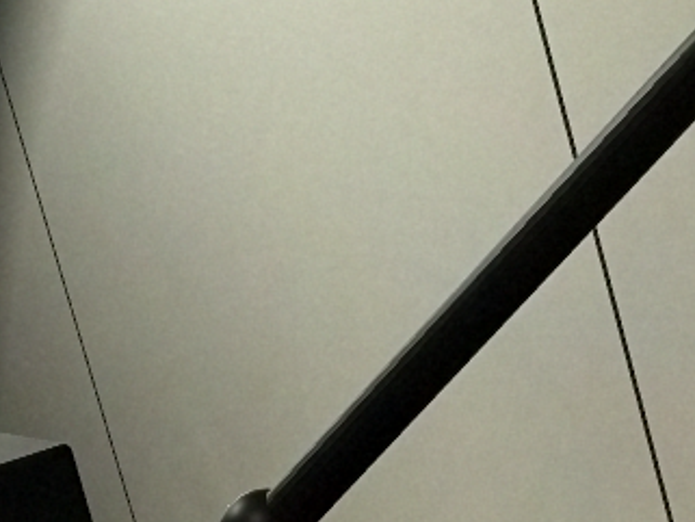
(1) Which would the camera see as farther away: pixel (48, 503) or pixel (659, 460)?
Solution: Pixel (659, 460).
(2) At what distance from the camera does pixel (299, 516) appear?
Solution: 920 millimetres.
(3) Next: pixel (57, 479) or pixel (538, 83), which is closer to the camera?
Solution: Pixel (57, 479).
